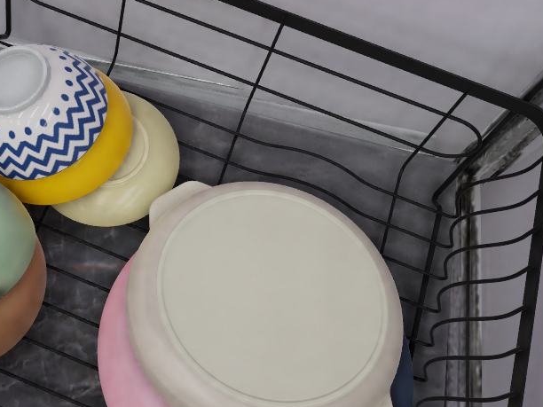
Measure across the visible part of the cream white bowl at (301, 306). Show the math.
Actual size ≈ 18.5 cm
Opposite edges: (125, 303), (402, 331)
Apparent size = √((402 − 125)² + (331 − 303)²) = 278 px
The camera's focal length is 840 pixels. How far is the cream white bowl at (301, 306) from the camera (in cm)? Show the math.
Distance = focal length × actual size ÷ apparent size = 840 × 18.5 ÷ 278 = 55.9 cm
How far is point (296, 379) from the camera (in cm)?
52.4
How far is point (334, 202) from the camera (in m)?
0.678
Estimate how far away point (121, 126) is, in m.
0.617
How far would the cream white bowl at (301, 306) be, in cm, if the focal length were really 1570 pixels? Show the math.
Distance = focal length × actual size ÷ apparent size = 1570 × 18.5 ÷ 278 = 104.5 cm
